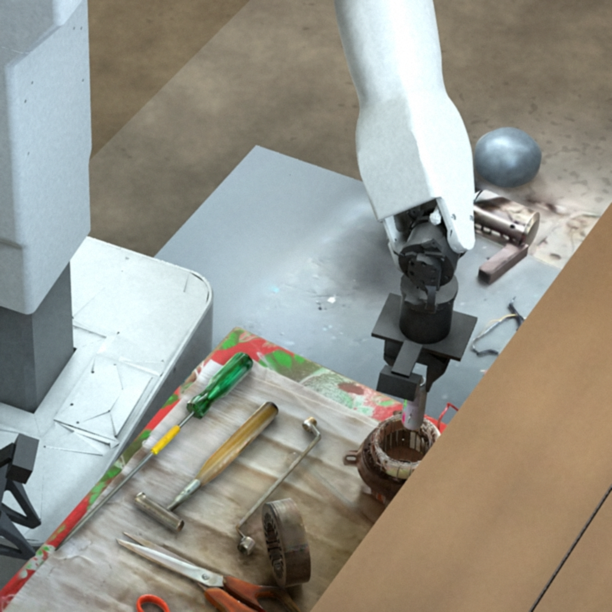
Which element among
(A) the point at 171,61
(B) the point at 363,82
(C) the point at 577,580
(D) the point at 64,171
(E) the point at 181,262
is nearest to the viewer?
(C) the point at 577,580

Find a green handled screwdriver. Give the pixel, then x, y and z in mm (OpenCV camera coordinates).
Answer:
[241, 365], at (-79, 73, 2758)

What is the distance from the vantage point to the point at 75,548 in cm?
258.4

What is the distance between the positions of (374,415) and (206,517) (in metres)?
0.260

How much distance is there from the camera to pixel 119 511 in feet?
8.608

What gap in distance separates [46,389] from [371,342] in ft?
1.979

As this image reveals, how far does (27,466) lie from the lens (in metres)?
2.274

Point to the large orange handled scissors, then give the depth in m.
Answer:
(228,600), 2.526 m

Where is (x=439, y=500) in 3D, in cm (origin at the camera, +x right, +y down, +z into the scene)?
(12.3, 17.9, 206.8)

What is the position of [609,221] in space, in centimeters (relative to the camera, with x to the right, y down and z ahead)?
(31.4, -8.8, 233.5)

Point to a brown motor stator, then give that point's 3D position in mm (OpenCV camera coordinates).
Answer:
(294, 551), at (-12, 272, 2495)

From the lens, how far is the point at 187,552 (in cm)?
258.7

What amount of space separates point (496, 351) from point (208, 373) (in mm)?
621

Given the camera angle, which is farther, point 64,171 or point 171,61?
point 171,61

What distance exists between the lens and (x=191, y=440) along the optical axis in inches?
106.44

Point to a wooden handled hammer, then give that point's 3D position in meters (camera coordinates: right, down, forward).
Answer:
(234, 451), at (-0.085, 0.173, 2.673)

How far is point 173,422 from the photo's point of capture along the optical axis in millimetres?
2722

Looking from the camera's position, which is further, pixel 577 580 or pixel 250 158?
pixel 250 158

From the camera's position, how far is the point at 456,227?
234.3 centimetres

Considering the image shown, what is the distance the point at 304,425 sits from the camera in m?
2.721

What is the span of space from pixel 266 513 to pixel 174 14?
4.670 feet
